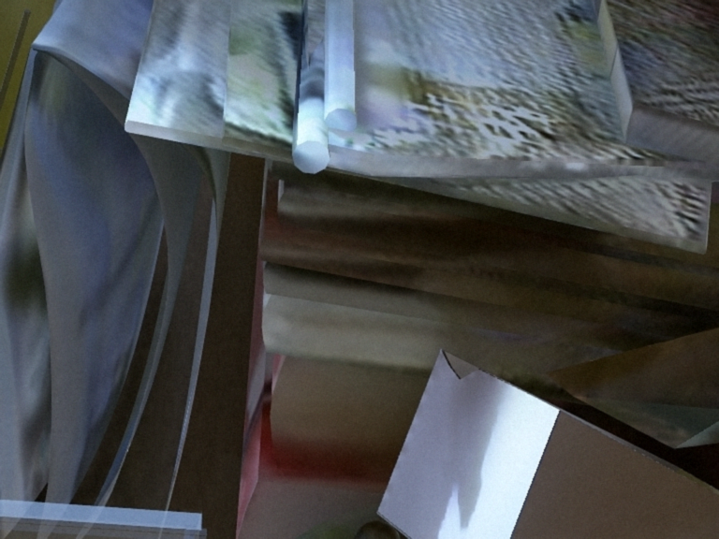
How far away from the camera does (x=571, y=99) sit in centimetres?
42.6

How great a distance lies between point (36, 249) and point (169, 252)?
0.048 m

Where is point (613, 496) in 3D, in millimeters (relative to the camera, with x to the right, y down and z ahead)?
(42, 37, 355)

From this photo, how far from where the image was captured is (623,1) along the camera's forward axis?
17.86 inches

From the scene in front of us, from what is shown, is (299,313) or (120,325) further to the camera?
(120,325)

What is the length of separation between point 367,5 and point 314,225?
0.164ft

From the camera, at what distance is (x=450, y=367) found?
1.361 feet

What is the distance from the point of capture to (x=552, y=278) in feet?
1.370

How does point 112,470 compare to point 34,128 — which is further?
point 112,470

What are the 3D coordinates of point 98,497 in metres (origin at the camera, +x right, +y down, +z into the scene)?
(-0.063, 0.055, 0.521)

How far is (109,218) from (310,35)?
9.9 centimetres

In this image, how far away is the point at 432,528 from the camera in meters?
0.391

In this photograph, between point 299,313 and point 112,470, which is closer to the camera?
point 299,313

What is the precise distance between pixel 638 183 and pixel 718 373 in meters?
0.043

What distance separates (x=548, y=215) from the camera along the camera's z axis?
396 millimetres

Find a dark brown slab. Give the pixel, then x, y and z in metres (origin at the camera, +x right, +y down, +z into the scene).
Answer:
[594, 257], at (0.045, -0.002, 0.413)

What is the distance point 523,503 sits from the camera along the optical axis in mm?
354

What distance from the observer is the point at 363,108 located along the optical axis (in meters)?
0.401
